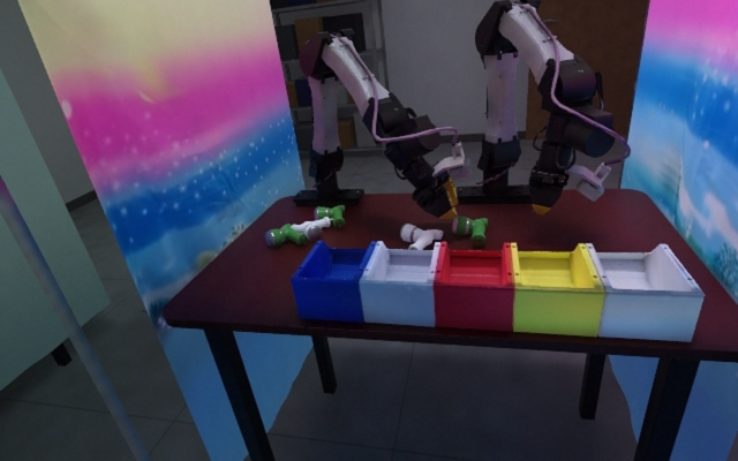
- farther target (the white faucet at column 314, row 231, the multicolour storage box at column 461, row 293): the white faucet
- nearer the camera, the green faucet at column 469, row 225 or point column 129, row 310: the green faucet at column 469, row 225
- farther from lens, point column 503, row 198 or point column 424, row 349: point column 424, row 349
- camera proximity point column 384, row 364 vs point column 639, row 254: point column 639, row 254
